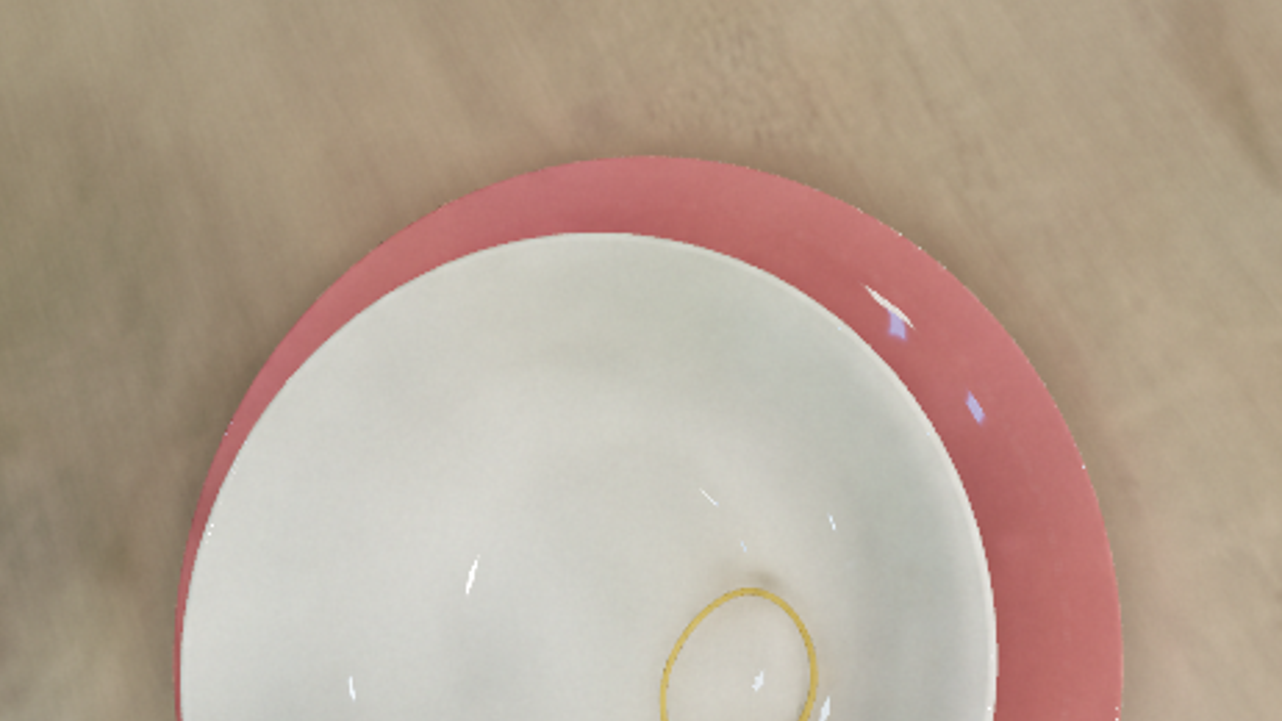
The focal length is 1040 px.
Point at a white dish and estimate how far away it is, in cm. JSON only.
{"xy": [498, 428], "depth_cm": 26.3}
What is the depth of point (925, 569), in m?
0.221
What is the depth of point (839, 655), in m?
0.239
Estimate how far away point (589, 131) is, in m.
0.308
